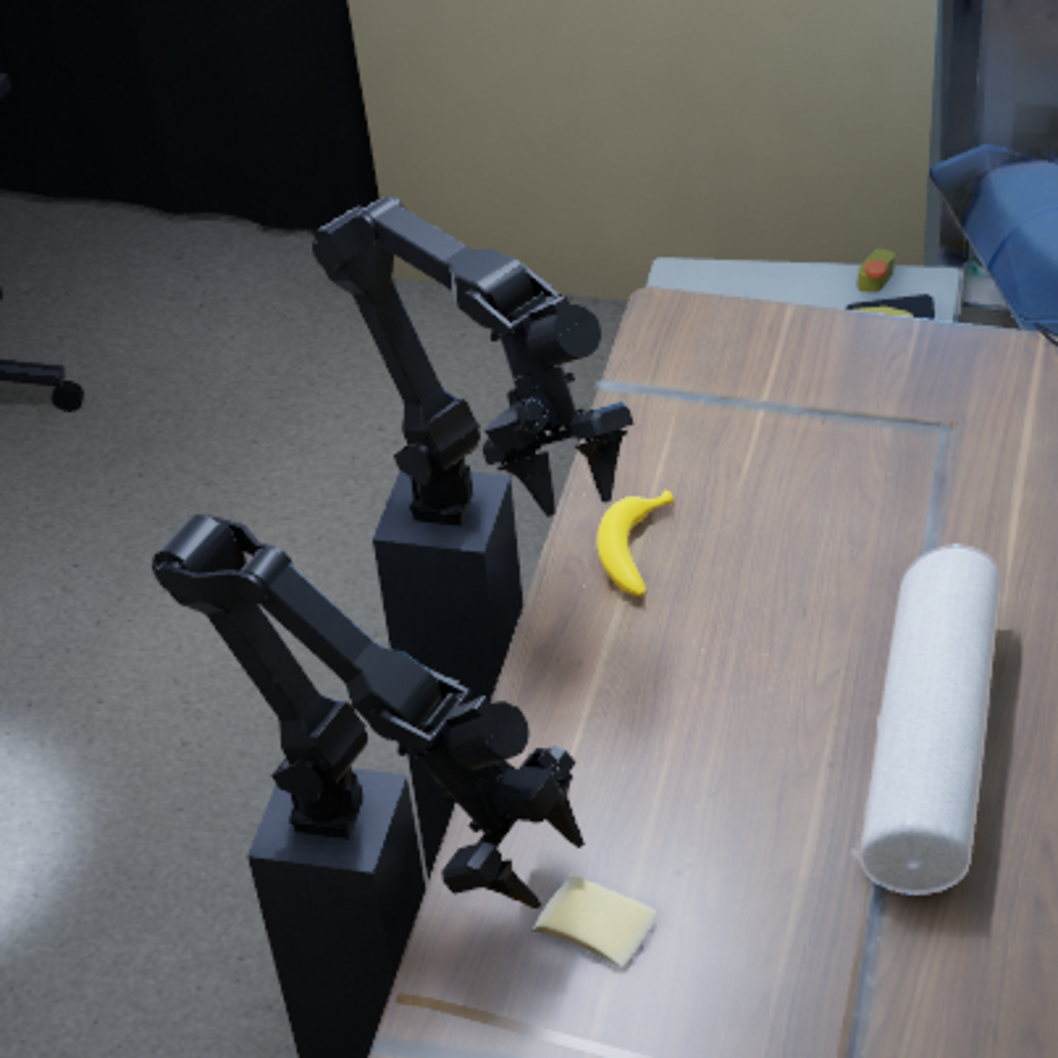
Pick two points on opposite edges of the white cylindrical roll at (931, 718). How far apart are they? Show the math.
True size: about 12.0 cm
Opposite edges: (879, 709), (986, 728)
Size in the image = sqrt((986 - 879)^2 + (728 - 709)^2) = 109 px
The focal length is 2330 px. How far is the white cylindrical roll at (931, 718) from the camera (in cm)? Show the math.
Depth = focal length * true size / size in the image = 2330 * 12.0 / 109 = 256.5 cm
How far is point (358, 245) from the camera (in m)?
2.61
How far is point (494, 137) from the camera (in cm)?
430.5
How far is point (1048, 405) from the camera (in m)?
3.03
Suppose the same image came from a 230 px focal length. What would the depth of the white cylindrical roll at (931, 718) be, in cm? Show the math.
Depth = focal length * true size / size in the image = 230 * 12.0 / 109 = 25.3 cm
